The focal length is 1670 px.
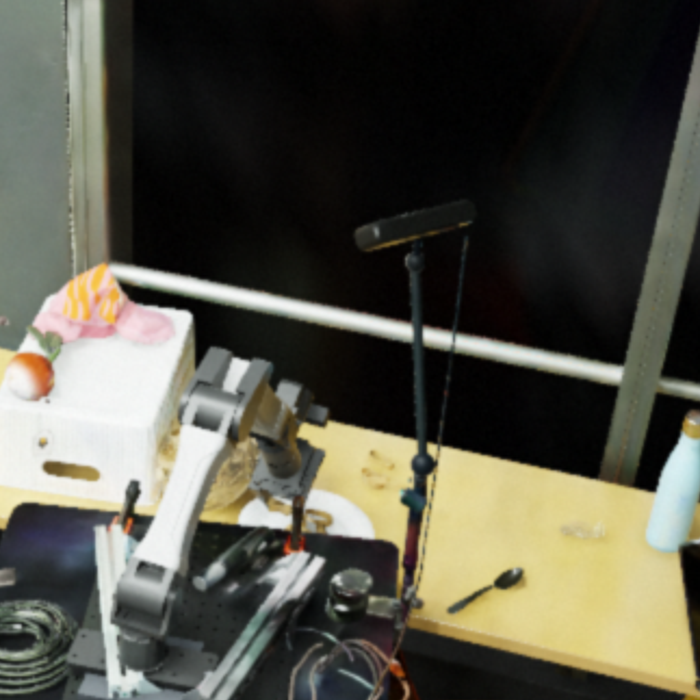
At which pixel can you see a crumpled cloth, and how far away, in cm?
(87, 317), 287.5 cm

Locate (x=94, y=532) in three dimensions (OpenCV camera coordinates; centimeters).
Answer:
(-38.9, 27.6, 251.4)

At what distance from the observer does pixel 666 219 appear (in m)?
2.725

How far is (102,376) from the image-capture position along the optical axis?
2.824 metres

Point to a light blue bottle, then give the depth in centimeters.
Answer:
[668,516], 275.8 centimeters

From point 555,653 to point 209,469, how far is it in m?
0.701

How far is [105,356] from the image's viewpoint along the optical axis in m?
2.872

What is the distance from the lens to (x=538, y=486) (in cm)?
292.4

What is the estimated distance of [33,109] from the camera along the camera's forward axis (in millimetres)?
2897

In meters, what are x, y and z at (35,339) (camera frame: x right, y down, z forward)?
(-0.531, -0.018, 2.811)

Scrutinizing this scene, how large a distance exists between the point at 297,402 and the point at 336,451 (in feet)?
1.322

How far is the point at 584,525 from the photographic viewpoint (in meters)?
2.844

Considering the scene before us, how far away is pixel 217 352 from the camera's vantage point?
2.303 meters

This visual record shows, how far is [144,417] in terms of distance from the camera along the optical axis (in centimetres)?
272.5
